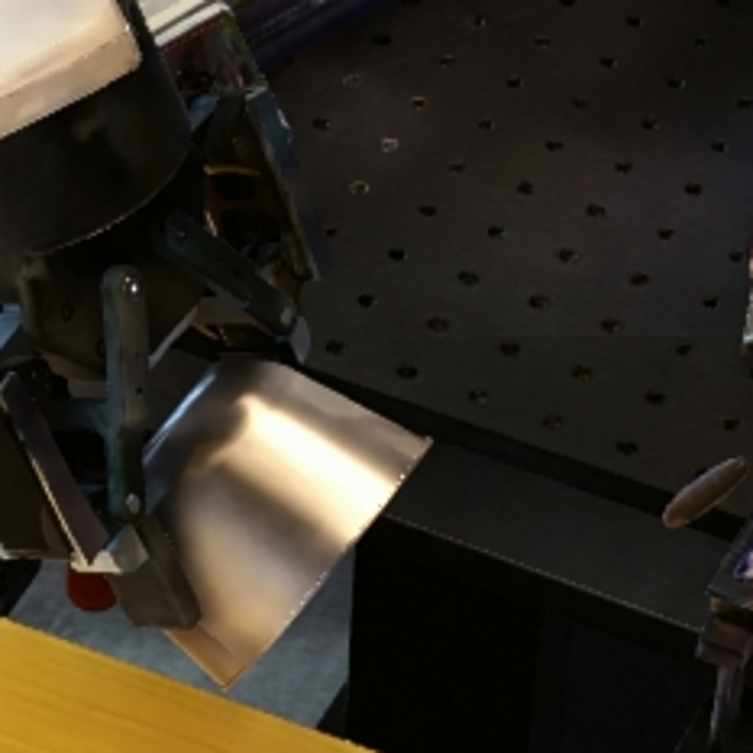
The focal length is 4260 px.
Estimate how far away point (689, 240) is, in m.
1.432
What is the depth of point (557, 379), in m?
1.381
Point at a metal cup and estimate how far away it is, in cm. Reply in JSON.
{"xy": [276, 444], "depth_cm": 114.2}
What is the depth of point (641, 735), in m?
2.085
